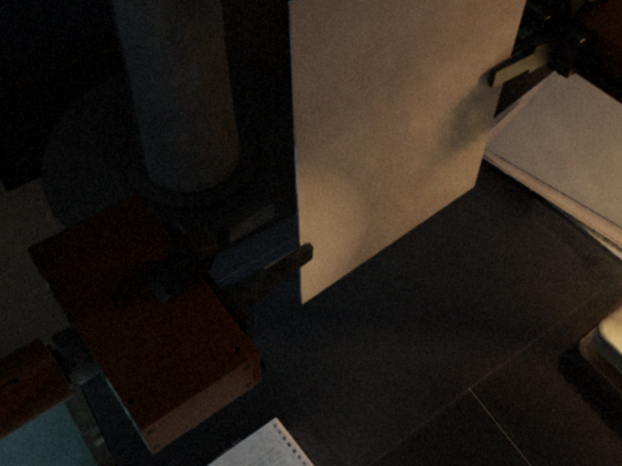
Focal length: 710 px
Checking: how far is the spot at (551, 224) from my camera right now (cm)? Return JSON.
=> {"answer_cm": 72.7}
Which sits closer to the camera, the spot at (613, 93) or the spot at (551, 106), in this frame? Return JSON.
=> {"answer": "spot at (613, 93)"}
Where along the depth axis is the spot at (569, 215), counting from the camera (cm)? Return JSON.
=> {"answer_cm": 73.1}
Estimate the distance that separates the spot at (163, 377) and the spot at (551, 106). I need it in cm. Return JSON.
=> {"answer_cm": 58.6}
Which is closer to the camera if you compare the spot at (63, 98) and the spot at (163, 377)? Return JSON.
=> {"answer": "spot at (163, 377)"}
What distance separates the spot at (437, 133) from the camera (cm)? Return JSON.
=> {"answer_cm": 55.2}
